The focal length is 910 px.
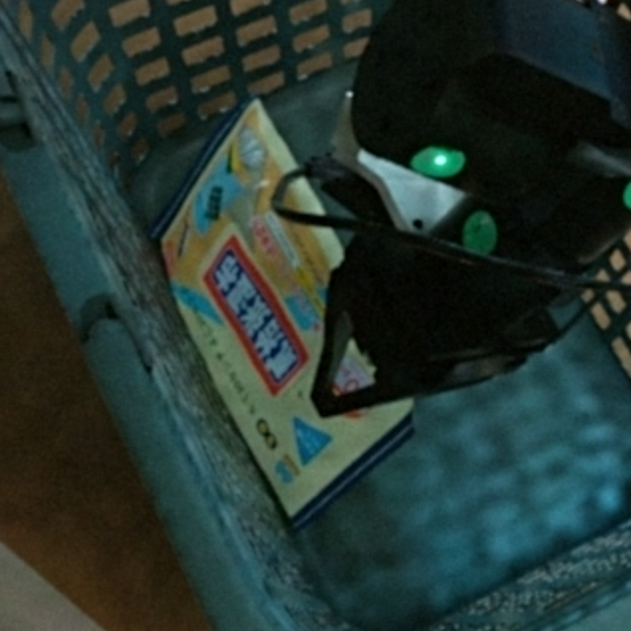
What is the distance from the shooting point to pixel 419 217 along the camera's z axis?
41.1cm

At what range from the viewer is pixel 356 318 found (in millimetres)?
404

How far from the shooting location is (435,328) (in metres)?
0.379

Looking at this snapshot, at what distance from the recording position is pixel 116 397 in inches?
11.76

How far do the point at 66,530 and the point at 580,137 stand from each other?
1.302 ft

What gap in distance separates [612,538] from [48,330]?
37.9cm

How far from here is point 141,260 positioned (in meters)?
0.513

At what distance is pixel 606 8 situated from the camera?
0.315 meters

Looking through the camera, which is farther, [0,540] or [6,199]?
[6,199]

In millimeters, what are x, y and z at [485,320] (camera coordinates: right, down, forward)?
(73, 2, 387)

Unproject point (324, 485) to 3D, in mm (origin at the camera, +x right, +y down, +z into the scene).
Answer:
(5, 95, 502)

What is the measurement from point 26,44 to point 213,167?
0.127 meters

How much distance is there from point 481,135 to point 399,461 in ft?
0.932

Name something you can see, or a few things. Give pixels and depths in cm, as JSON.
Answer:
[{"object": "grey plastic basket", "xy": [443, 556], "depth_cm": 51.8}]

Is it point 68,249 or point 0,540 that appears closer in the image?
point 68,249

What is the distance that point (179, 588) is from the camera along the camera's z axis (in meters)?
0.544

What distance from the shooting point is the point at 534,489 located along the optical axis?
20.95 inches
